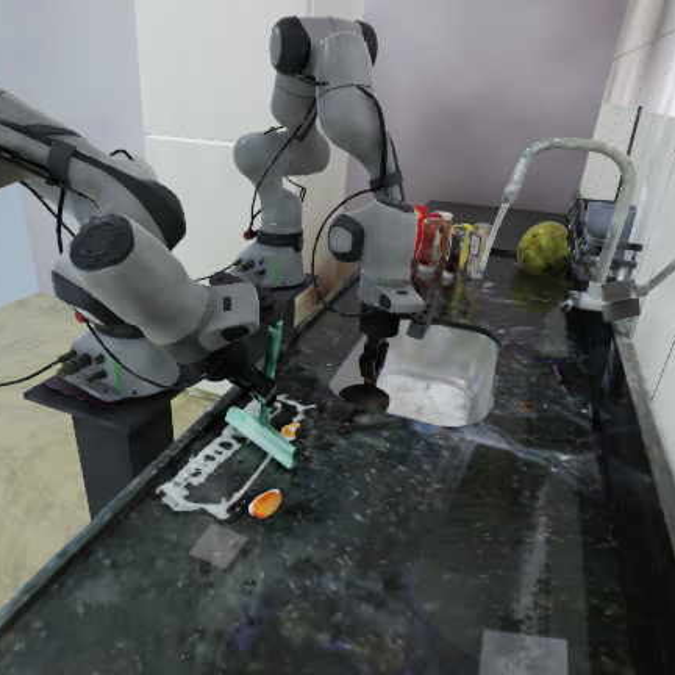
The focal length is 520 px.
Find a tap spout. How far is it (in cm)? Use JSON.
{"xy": [600, 275], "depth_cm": 87.5}
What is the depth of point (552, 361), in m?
1.08
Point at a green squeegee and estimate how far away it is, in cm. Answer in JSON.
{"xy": [289, 458], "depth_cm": 74.7}
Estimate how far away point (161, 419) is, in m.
1.02
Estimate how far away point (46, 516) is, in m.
1.94
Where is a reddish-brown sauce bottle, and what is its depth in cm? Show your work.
Pixel: (432, 253)
Opposite edges: (427, 266), (433, 217)
Size in pixels = sqrt((433 - 427)**2 + (266 - 217)**2) = 49 px
True size ~ 14.6 cm
Distance from the camera = focal length * true size / size in pixels = 520 * 14.6 / 49 = 154.9 cm
